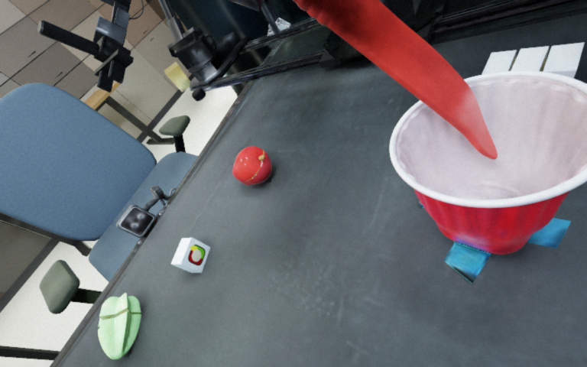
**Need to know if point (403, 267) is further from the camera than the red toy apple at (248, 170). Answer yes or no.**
No

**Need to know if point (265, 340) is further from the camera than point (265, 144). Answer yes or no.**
No

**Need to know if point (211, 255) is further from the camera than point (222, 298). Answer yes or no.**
Yes

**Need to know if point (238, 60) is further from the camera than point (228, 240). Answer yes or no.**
Yes

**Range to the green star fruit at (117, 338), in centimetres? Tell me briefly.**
It's roughly 31.9 centimeters from the lens.

